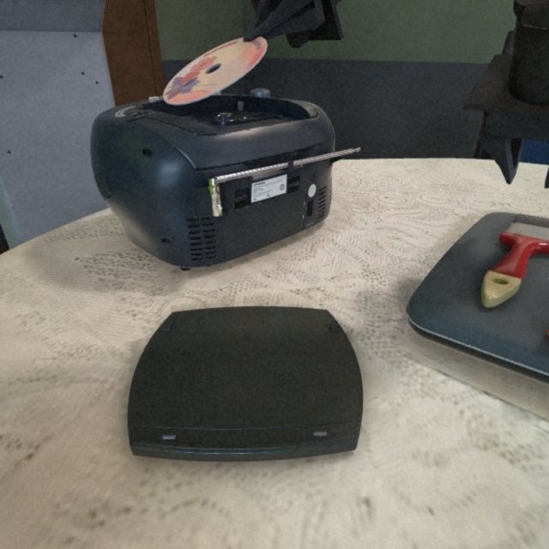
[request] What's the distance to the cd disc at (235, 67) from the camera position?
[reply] Around 0.394 m.
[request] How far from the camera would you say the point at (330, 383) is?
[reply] Around 0.260 m.
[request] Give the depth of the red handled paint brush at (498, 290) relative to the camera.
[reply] Around 0.293 m.
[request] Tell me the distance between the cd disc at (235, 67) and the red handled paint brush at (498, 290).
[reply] Around 0.310 m.
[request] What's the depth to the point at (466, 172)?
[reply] Around 0.715 m.
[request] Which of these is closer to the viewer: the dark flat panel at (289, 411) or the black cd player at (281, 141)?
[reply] The dark flat panel.
